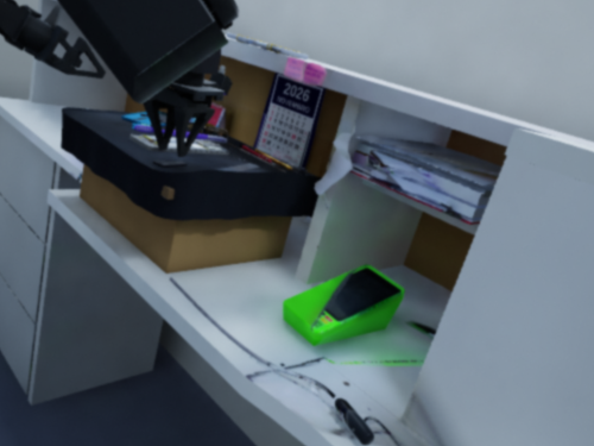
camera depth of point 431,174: 697 mm
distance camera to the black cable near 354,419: 533 mm
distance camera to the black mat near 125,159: 747 mm
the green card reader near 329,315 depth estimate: 692 mm
